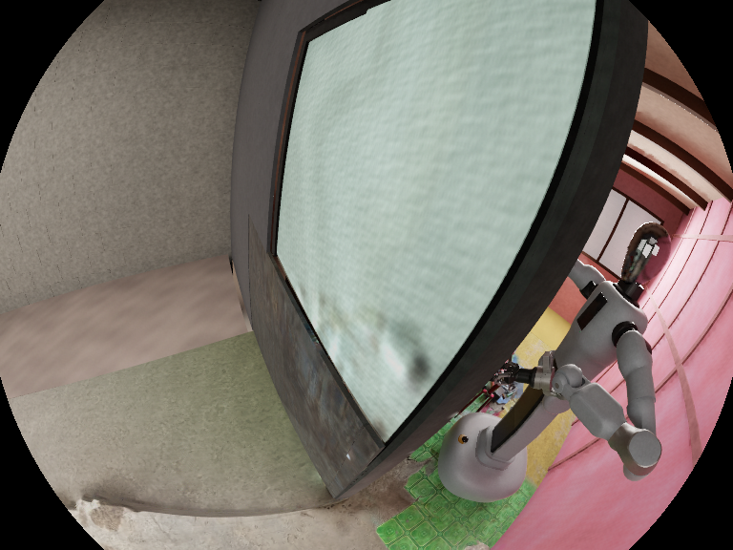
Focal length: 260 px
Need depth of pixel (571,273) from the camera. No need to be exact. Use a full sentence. The camera's distance to pixel (571,273) comes out to 86 cm.
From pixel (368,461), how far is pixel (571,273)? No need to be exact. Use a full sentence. Measured point to point, pixel (368,461) and pixel (571,273) are 103 cm apart.
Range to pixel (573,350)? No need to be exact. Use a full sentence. The range from the camera to pixel (573,350) is 72 cm.
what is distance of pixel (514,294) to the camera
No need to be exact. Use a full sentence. Measured from the camera, pixel (514,294) is 24 cm away.
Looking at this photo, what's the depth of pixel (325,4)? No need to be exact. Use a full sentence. Relative to the camera, pixel (325,4) sits at a depth of 42 cm.
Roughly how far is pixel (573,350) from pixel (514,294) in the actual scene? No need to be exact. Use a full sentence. Pixel (573,350) and pixel (514,294) sit about 81 cm from each other.
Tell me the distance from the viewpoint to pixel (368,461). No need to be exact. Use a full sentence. Pixel (368,461) is at a depth of 56 cm.
